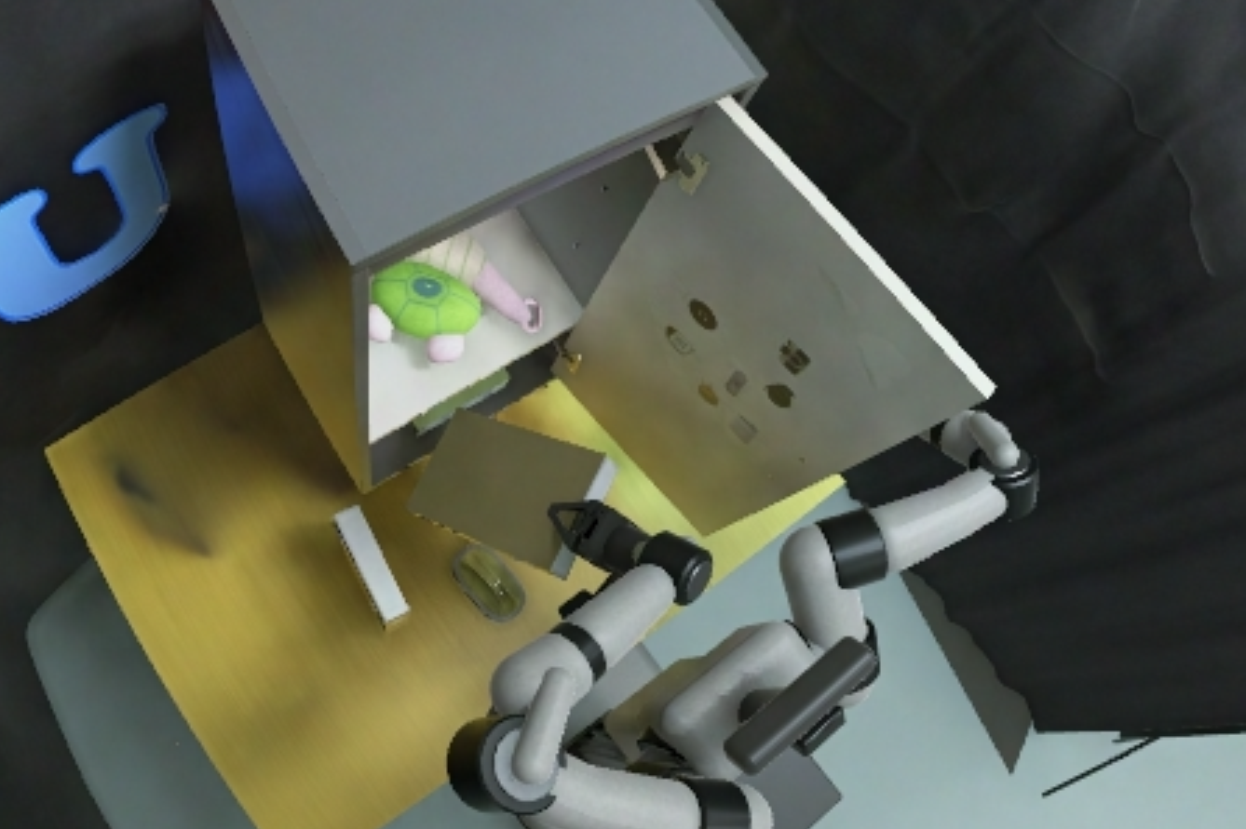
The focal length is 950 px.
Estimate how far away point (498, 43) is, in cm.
72.9
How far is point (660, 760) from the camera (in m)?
0.954
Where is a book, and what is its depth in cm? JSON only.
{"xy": [493, 506], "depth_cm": 114.9}
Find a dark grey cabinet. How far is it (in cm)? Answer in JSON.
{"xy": [493, 82], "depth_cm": 71.5}
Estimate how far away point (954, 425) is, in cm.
121.0
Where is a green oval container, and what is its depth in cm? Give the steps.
Pixel: (487, 570)
Endpoints: (461, 549), (516, 616)
Apparent span = √((516 − 461)² + (616 − 549)²) = 87 px
Real span ≈ 13.9 cm
Depth = focal length × real span / apparent span = 950 × 13.9 / 87 = 151.8 cm
